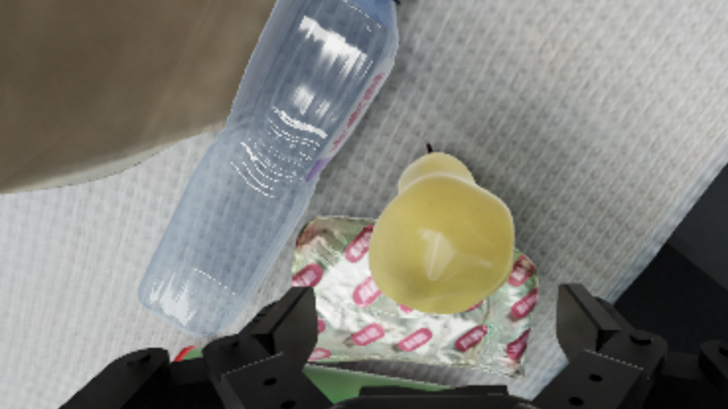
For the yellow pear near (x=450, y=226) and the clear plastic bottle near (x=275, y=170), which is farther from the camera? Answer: The clear plastic bottle.
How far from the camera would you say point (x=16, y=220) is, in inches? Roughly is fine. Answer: 13 inches.
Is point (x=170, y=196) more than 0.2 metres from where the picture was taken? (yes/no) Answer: Yes.
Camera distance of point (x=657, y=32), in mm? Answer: 214 millimetres.
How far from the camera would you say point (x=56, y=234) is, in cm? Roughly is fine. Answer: 33 centimetres.
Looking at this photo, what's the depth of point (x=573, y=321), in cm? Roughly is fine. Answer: 12 centimetres.
